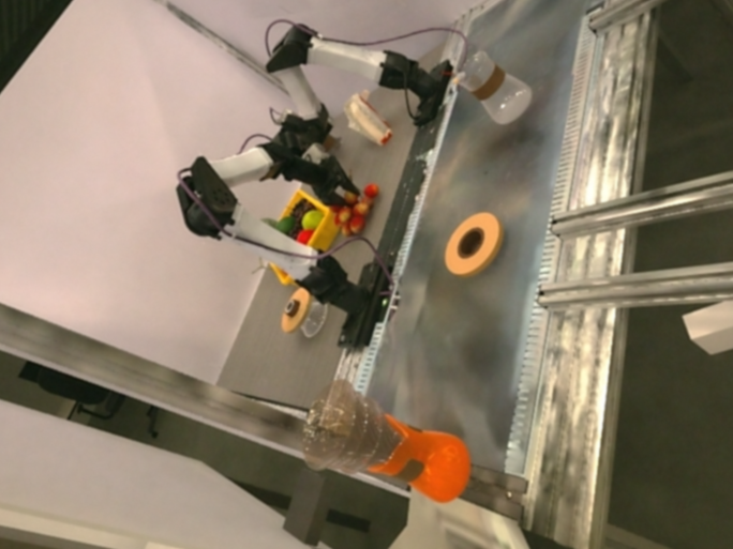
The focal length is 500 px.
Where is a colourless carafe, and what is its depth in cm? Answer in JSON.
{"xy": [494, 93], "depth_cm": 94.6}
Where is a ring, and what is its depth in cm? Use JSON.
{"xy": [461, 253], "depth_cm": 86.8}
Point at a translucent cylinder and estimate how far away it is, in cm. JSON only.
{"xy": [346, 426], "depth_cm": 64.9}
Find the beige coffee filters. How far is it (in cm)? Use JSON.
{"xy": [356, 118], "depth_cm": 145.0}
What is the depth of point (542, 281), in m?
0.727
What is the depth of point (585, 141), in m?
0.797
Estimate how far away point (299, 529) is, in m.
0.903
